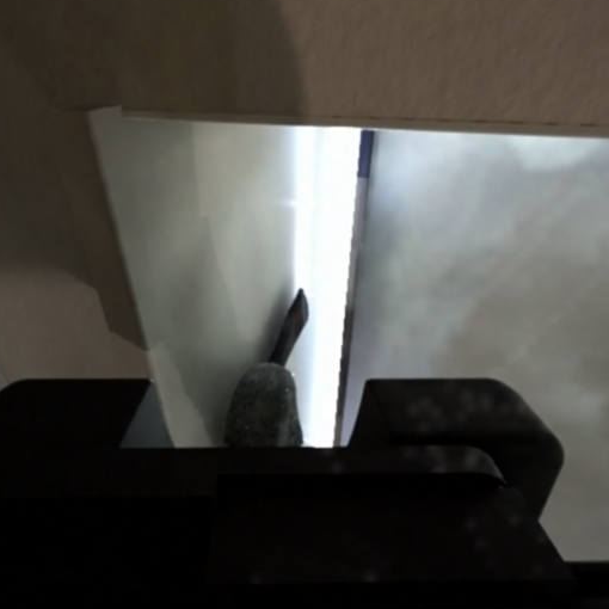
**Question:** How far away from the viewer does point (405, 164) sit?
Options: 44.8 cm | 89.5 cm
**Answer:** 44.8 cm

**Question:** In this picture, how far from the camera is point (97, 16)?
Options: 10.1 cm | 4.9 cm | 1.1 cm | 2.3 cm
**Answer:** 10.1 cm

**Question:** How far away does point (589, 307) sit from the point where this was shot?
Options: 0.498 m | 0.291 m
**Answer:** 0.498 m

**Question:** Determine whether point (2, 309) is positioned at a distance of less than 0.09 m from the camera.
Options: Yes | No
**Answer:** No

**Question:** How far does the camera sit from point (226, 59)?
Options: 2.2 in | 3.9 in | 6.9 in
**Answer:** 3.9 in

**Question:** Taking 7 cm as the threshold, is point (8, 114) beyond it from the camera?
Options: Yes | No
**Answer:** Yes

